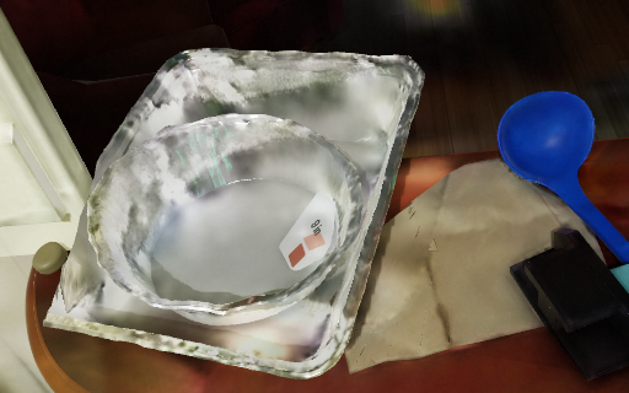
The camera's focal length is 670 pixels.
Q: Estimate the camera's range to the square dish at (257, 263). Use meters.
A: About 0.566 m from the camera.
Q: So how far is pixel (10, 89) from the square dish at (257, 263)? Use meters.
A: Around 0.232 m.
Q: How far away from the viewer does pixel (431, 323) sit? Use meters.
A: Estimated at 0.499 m.
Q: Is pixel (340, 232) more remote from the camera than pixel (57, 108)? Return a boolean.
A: False
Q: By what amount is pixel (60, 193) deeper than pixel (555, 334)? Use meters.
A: Roughly 0.092 m.
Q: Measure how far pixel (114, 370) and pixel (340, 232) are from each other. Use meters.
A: About 0.207 m apart.
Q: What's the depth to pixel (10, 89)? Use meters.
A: It's 0.488 m away.
